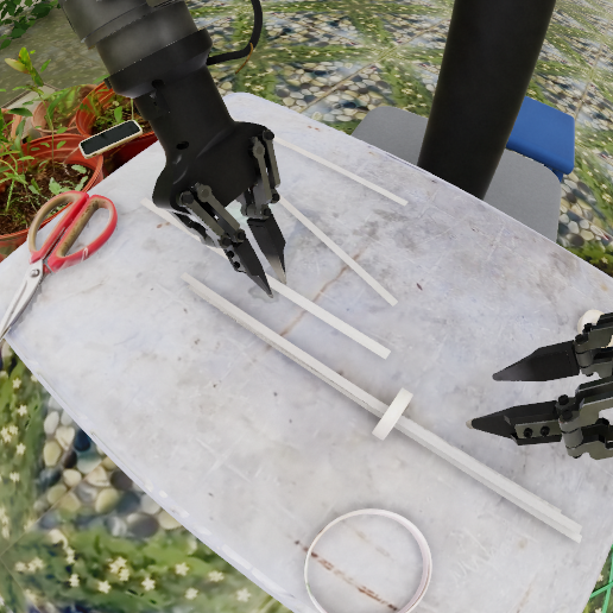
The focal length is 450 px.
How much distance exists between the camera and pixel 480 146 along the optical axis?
0.575 meters

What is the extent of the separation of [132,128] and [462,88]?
0.691m

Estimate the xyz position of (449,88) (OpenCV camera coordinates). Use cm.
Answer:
(20.0, -29.0, 53.4)

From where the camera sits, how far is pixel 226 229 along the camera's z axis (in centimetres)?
29.2

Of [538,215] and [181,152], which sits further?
[538,215]

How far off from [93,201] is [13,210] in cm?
60.9

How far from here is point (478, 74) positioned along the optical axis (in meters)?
0.485

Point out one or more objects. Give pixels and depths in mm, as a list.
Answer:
- terracotta plant pot (17, 185): 894 mm
- thin white ring (423, 547): 279 mm
- black smartphone (120, 138): 842 mm
- white strip (365, 342): 371 mm
- red scissors (24, 294): 370 mm

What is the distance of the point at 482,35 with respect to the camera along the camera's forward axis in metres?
0.441

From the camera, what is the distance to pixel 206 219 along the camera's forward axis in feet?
0.873

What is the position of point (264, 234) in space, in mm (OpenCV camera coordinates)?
(-31, -52, 321)

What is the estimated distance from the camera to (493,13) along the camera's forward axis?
1.349 ft

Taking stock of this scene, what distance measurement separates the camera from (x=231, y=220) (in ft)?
0.920

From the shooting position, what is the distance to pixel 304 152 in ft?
1.622

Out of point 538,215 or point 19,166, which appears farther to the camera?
point 19,166

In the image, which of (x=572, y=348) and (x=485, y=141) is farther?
(x=485, y=141)

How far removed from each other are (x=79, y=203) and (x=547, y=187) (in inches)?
34.37

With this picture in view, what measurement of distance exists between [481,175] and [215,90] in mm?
503
